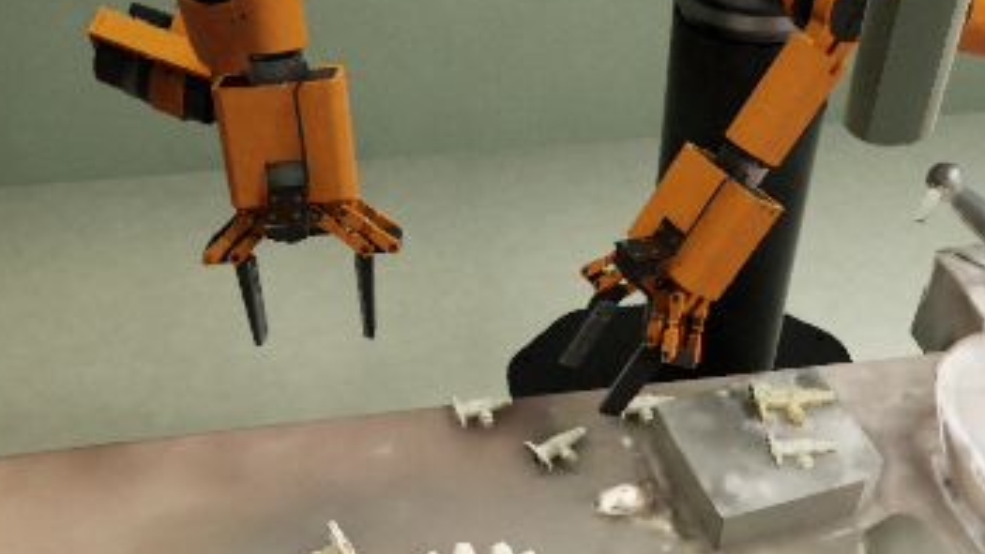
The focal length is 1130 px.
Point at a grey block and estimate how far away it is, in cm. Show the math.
Position in the image: (688, 431)
Opposite edges: (675, 480), (861, 430)
Size in pixels = sqrt((861 - 675)**2 + (480 - 430)**2) = 193 px
Physical size ~ 14.7 cm
Depth = focal length * physical size / size in pixels = 1130 * 14.7 / 193 = 86.1 cm
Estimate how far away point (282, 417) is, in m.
2.100
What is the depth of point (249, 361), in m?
2.218
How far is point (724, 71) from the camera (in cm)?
103.3
